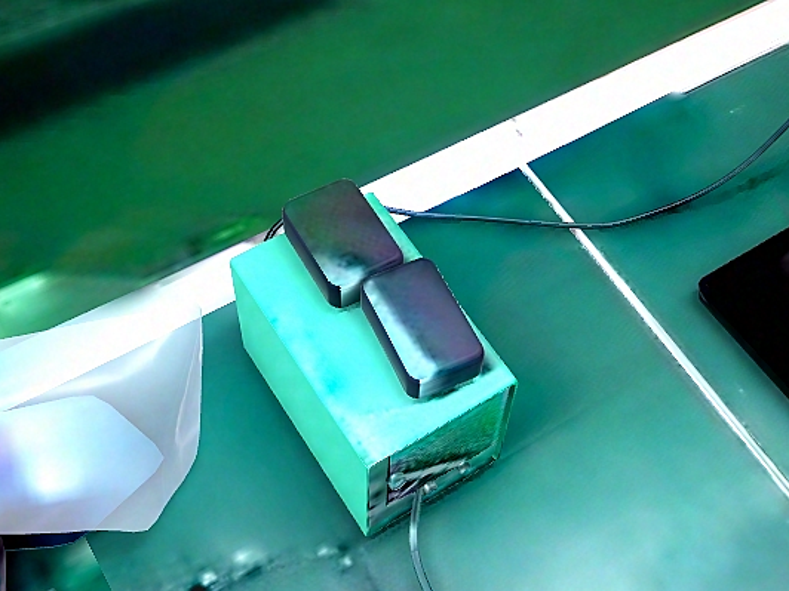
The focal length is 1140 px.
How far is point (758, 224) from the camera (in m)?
0.720
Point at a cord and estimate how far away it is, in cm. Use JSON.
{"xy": [453, 215], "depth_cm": 70.3}
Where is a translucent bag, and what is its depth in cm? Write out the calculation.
Location: (43, 455)
Edges: (88, 321), (88, 532)
Apparent size = 532 − 321 = 211 px
Real size ≈ 10.1 cm
Distance = focal length × real size ÷ apparent size = 1140 × 10.1 ÷ 211 = 54.6 cm
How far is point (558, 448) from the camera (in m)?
0.628
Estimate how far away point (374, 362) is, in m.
0.541
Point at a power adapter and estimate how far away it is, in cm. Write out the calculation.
Location: (414, 291)
Edges: (303, 194), (465, 380)
Apparent size = √((465 − 303)² + (380 − 194)²) = 247 px
Real size ≈ 12.4 cm
Distance = focal length × real size ÷ apparent size = 1140 × 12.4 ÷ 247 = 57.2 cm
